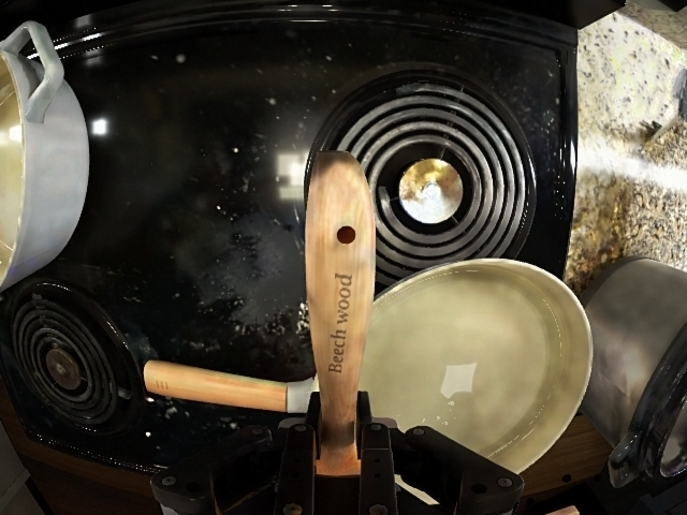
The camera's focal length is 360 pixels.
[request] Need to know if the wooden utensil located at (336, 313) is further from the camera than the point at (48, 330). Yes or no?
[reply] no
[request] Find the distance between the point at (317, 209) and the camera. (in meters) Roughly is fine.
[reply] about 0.10 m
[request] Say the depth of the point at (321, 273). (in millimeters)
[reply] about 109 mm
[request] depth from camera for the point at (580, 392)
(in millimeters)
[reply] about 308 mm
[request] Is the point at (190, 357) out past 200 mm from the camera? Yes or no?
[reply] yes
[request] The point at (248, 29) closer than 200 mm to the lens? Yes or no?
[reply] no
